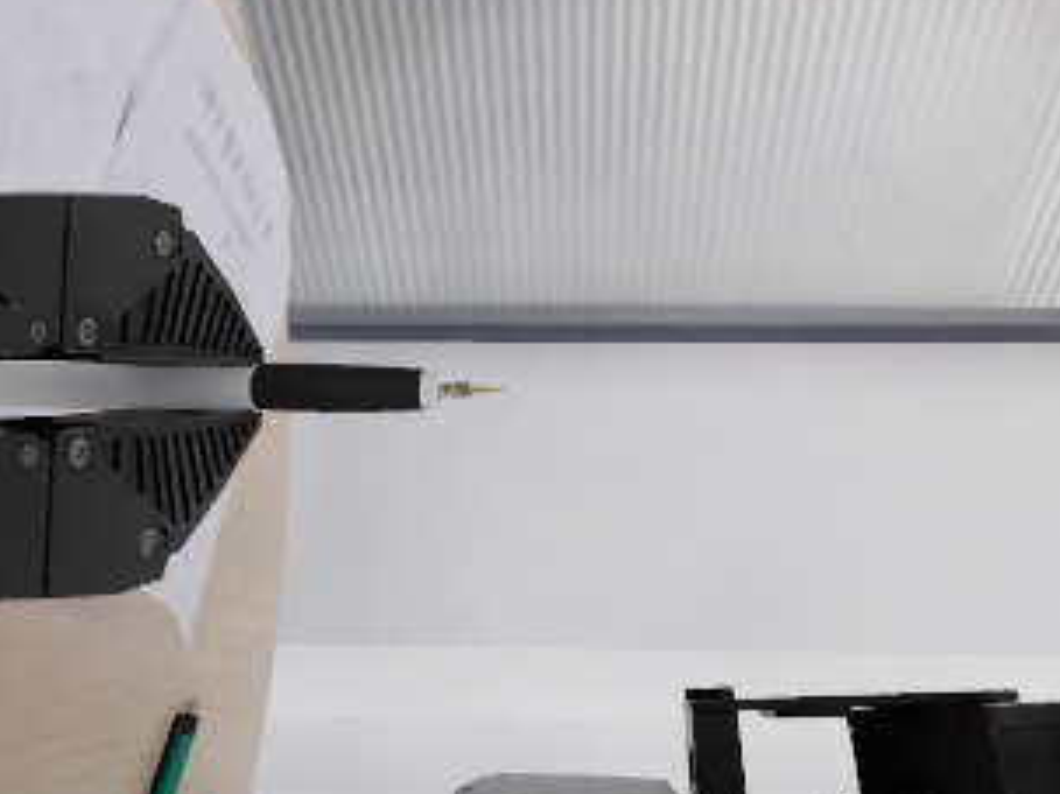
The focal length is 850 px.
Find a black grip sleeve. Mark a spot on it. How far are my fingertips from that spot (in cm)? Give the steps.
Where the fingertips would meet: at (203, 387), depth ≈ 19.9 cm
Black grip sleeve: at (355, 386), depth ≈ 18.9 cm
Forward = object depth - fingertip depth = 18.9 - 19.9 = -1.0 cm
Right of the fingertips ≈ 3.7 cm
Down from the fingertips ≈ -0.1 cm
Distance = √(forward² + right² + down²) = √((-1.0)² + 3.7² + (-0.1)²) = 3.8 cm
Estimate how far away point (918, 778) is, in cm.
21.6
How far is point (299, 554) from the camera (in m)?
1.10
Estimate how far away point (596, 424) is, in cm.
126.4
